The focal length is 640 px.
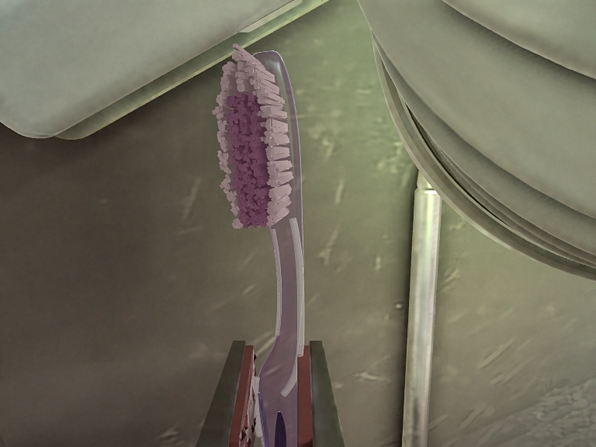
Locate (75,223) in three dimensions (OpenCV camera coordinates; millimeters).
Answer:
(-68, 0, 196)

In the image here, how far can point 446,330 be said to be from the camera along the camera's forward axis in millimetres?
205

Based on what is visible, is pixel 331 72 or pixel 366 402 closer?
pixel 331 72

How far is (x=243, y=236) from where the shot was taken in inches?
7.76

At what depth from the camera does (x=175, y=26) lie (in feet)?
0.432

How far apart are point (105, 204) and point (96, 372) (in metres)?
0.057

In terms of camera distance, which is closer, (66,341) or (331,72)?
(331,72)

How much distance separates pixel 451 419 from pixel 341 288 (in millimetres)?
59

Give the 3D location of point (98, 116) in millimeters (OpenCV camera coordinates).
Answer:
(-50, -27, 162)

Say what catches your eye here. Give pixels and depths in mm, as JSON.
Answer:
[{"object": "purple toothbrush", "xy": [262, 132], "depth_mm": 143}, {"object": "metal carving instrument", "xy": [428, 241], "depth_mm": 188}]

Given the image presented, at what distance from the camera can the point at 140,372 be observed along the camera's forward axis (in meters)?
0.209

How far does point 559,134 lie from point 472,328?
7.02 inches

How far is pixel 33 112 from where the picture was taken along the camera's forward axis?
137 mm

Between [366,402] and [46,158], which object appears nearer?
[46,158]

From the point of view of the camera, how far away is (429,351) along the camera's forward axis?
0.198m

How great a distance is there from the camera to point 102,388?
210 mm

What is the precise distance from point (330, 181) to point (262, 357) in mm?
61

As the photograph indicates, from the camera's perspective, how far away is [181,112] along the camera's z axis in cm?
18.7
